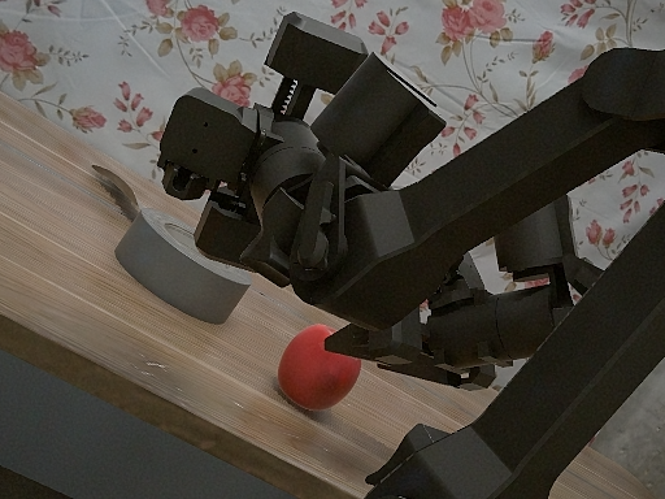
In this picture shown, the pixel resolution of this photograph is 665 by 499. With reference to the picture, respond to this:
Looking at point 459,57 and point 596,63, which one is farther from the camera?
point 459,57

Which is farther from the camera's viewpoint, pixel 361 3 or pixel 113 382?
pixel 361 3

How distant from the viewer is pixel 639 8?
5.221 feet

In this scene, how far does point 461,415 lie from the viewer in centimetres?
137.8

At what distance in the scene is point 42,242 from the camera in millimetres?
914

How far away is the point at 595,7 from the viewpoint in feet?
5.164

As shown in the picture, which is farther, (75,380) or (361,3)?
(361,3)

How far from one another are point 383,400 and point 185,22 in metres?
0.590

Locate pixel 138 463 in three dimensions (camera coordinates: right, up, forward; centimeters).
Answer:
(-45.5, -50.0, 242.4)

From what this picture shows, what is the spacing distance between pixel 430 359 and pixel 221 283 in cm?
21.2

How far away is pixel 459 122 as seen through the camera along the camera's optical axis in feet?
5.173

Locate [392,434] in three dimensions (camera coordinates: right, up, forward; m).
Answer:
(0.063, -0.192, 1.076)

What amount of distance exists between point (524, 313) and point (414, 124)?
11.07 inches

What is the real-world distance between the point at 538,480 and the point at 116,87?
105.1cm

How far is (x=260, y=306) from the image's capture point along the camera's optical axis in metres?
1.214

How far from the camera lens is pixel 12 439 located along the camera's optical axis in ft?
7.632

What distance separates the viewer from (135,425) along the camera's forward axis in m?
2.391
